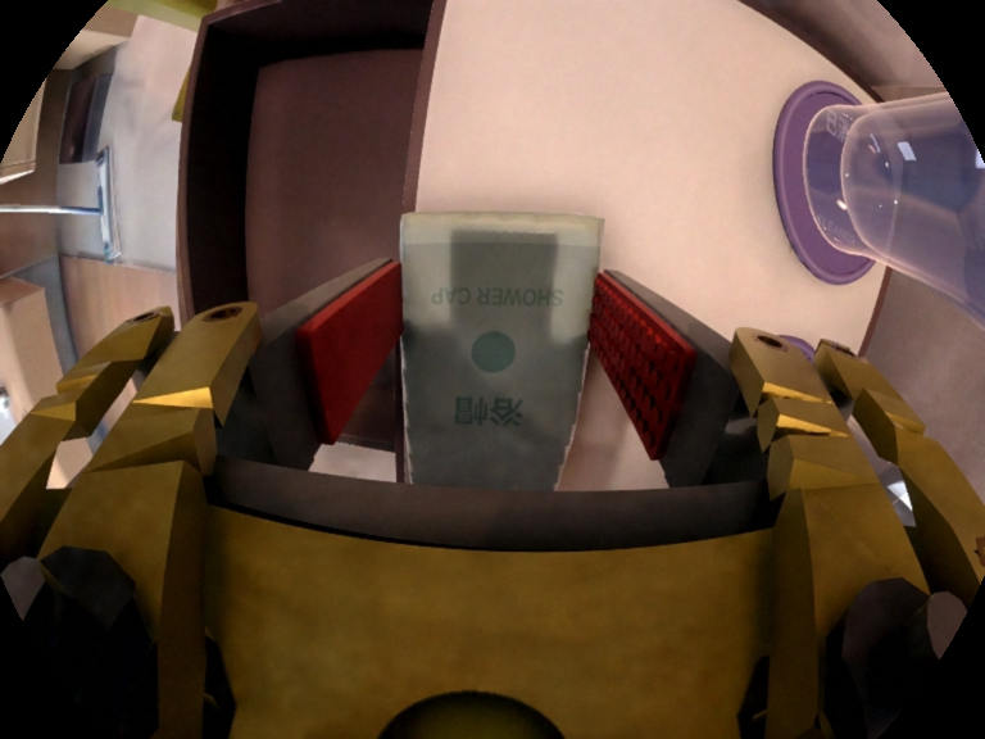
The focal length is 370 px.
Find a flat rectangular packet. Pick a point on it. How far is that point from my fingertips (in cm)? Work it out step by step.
Where the fingertips would meet: at (496, 299), depth ~ 10.6 cm
Flat rectangular packet: at (520, 390), depth ~ 11.6 cm
Forward = object depth - fingertip depth = 11.6 - 10.6 = 1.0 cm
Right of the fingertips ~ 0.8 cm
Down from the fingertips ~ 2.7 cm
Straight-line distance = sqrt(forward**2 + right**2 + down**2) = sqrt(1.0**2 + 0.8**2 + 2.7**2) = 3.0 cm
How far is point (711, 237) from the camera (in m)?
0.106
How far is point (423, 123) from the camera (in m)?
0.094
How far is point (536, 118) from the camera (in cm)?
9.3
